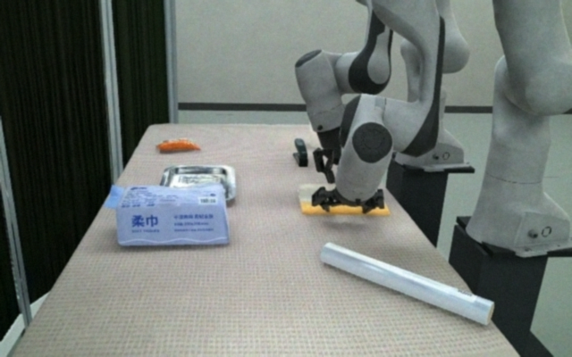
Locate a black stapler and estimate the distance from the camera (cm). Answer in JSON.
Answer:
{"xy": [301, 162], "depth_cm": 145.7}

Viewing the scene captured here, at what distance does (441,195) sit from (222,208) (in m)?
0.799

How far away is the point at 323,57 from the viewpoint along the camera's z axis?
1133 mm

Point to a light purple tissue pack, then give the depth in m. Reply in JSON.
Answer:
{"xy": [180, 207], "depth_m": 0.960}

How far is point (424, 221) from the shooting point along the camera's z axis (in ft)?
5.022

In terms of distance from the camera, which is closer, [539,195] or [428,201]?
[539,195]

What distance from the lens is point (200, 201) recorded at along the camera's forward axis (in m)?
0.971

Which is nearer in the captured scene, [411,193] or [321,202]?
[321,202]

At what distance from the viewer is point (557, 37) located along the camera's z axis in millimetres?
860

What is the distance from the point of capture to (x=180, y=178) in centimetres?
132.9

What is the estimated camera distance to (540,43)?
2.820 feet

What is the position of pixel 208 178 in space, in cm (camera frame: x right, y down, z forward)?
(-20.8, -0.1, 134.0)

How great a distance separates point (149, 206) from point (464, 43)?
0.912 meters

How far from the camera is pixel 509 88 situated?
91.9cm

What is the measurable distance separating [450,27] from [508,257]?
0.653 meters

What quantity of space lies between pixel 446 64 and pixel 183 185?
2.491 ft

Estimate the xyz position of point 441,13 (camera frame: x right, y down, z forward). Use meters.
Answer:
(0.412, -0.439, 1.322)

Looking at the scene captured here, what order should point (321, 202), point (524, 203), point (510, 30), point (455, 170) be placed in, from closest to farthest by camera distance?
point (510, 30), point (524, 203), point (321, 202), point (455, 170)

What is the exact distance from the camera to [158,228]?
3.159 feet
